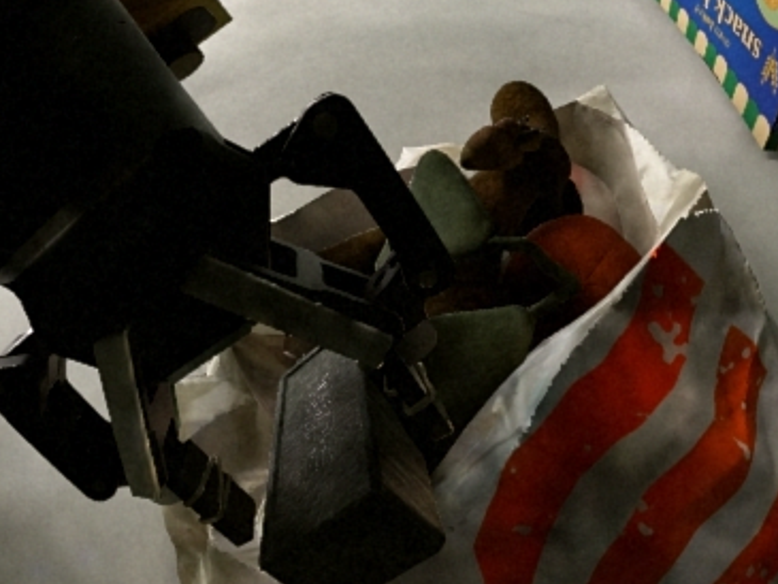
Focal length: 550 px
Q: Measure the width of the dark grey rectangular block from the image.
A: 5.7 centimetres
